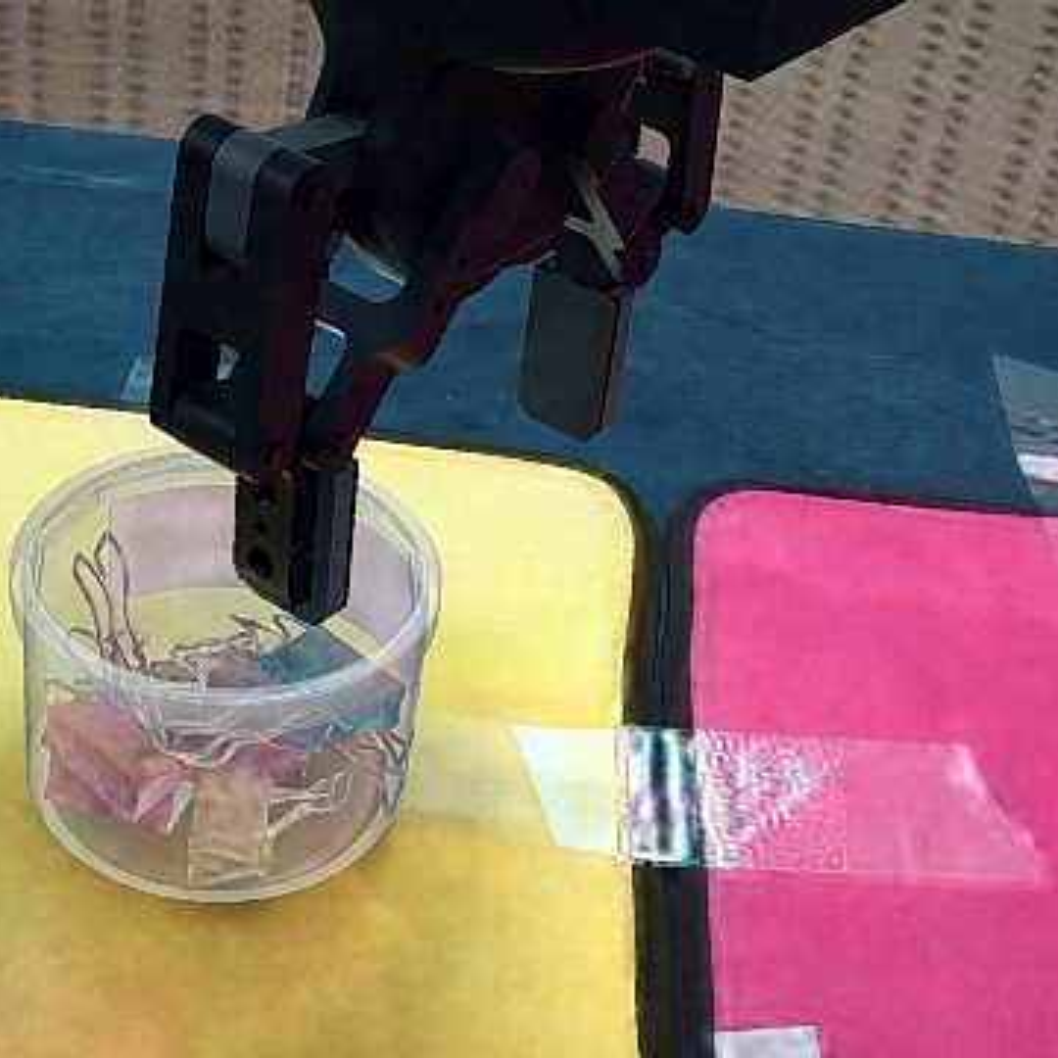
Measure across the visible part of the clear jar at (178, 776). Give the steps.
Real size ≈ 8.9 cm
Edges: (27, 771), (405, 785)
Size in pixels = sqrt((405 - 27)^2 + (785 - 771)^2) = 378 px
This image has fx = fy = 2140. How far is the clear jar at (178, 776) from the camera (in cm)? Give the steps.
Distance = focal length * real size / size in pixels = 2140 * 8.9 / 378 = 50.4 cm
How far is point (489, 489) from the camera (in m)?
0.652
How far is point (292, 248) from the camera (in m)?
0.349
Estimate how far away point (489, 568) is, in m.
0.620
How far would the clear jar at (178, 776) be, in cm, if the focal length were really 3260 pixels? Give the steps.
Distance = focal length * real size / size in pixels = 3260 * 8.9 / 378 = 76.8 cm
